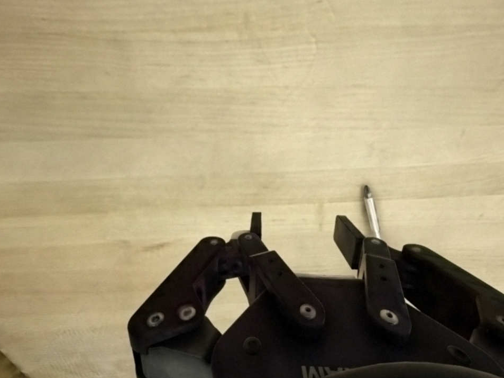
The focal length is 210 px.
The Euclidean distance from the gripper fingertips to pixel <250, 35> is 6 inches.
The fingertips would come level with pixel <503, 240> after a forward move of 4 inches.
The gripper's vertical error to pixel <503, 240>, expressed in its own frame, is 3 inches down.
The camera sees pixel <137, 191> at a depth of 9 inches.
The end effector points straight at pixel <137, 191> after shifting 7 inches left and 0 inches up.
